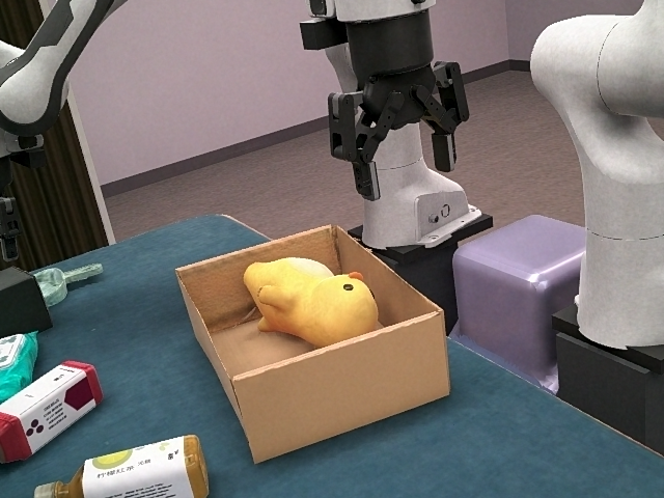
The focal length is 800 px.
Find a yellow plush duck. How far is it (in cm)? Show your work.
Location: (278, 287)
Edge pixels: (300, 336), (320, 263)
Apparent size = √((320 - 300)² + (336 - 263)²) = 76 px
True size ≈ 10.8 cm
Distance from the camera = focal length × true size / apparent size = 800 × 10.8 / 76 = 113.7 cm
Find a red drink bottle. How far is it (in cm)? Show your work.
Location: (23, 421)
Edge pixels: (27, 387), (60, 432)
Apparent size = √((60 - 27)² + (432 - 387)²) = 56 px
True size ≈ 7.3 cm
Distance from the camera = focal length × true size / apparent size = 800 × 7.3 / 56 = 104.3 cm
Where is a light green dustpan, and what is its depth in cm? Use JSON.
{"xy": [57, 292], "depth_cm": 143.0}
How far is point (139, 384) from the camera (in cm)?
112.0
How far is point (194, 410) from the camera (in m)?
1.04
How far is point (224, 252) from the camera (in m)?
1.53
